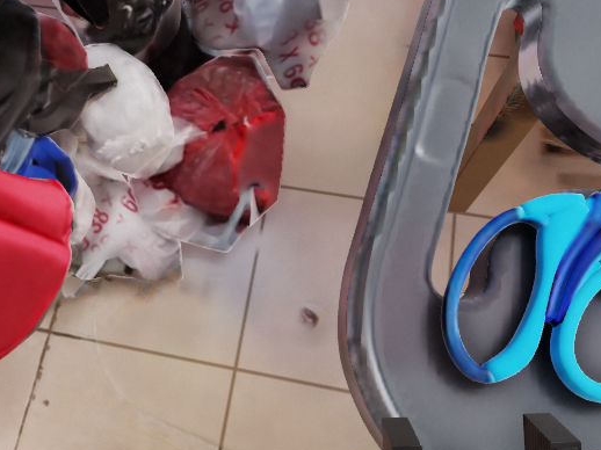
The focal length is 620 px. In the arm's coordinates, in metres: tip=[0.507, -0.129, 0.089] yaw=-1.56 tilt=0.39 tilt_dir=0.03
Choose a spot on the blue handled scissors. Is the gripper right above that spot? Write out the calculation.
Blue handled scissors: pixel (567, 252)
Spot straight below the gripper: (444, 443)
Offset right in the image ≈ 0.051 m
Offset up in the image ≈ 0.062 m
Image right, in the arm's axes = (cos(yaw), sin(yaw)) = (cos(-1.56), sin(-1.56)) = (0.011, -1.000)
Image up, in the arm's axes = (-sin(yaw), cos(yaw)) = (1.000, 0.011)
Move = offset right * image right + offset up * image up = 0.051 * (0.011, -1.000) + 0.062 * (1.000, 0.011) = (0.063, -0.050) m
Target = tip + move = (0.507, -0.129) + (0.063, -0.050) = (0.570, -0.179) m
Distance to move = sqrt(0.063^2 + (-0.050)^2) = 0.080 m
Lined up (within 0.02 m)? 0.080 >= 0.02, so no
